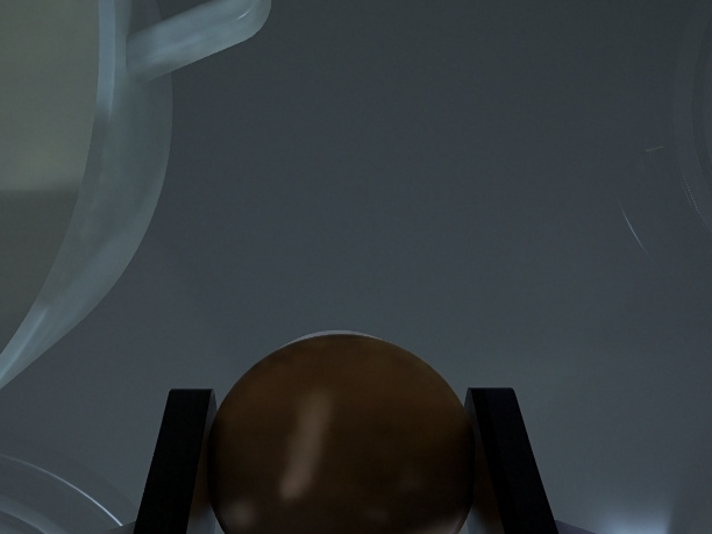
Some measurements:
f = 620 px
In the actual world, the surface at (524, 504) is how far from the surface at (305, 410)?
About 35 mm.

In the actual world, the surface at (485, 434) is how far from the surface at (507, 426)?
About 4 mm.

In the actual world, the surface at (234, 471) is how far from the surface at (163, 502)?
About 15 mm.

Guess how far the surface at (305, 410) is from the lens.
About 98 mm.

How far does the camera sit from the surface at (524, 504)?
About 87 mm.

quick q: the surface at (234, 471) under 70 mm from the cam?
No.

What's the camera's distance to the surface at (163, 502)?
About 85 mm.

